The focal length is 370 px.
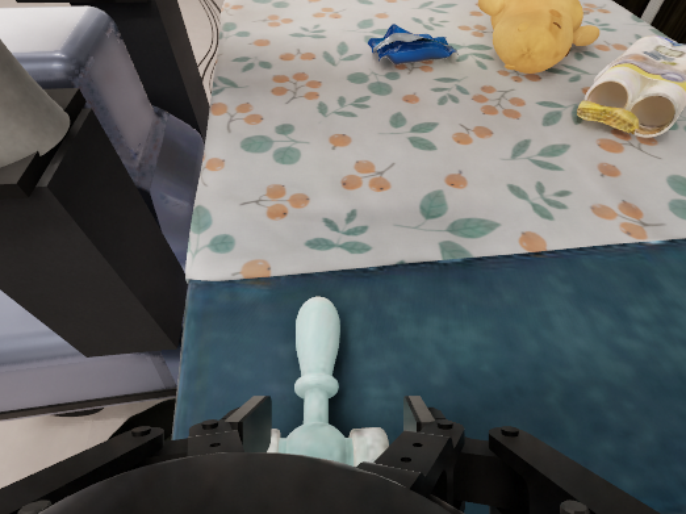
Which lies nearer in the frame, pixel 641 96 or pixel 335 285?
pixel 335 285

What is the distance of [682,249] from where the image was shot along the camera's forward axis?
12.21 inches

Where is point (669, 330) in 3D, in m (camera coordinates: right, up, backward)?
(0.242, -0.055, -0.258)

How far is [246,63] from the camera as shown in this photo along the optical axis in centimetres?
53.8

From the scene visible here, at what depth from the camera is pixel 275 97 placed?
478 mm

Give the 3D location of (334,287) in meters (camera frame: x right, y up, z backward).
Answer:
(-0.005, -0.025, -0.290)

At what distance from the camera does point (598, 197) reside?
354mm

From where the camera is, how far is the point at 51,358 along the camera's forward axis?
2.126 feet

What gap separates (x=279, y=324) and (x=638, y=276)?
28.9 centimetres

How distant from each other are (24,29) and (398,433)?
0.70 m

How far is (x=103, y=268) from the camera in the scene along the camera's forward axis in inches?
18.30

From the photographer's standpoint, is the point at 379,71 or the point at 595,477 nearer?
the point at 595,477

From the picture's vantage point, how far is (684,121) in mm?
442

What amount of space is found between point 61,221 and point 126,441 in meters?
0.39

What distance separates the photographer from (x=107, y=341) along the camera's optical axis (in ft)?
1.92

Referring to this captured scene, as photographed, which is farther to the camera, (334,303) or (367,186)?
(367,186)

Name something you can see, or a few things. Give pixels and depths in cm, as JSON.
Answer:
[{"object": "blue snack packet", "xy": [415, 45], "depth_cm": 52.6}, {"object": "orange plush toy", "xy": [526, 12], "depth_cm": 51.5}]

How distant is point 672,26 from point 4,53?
154.5cm
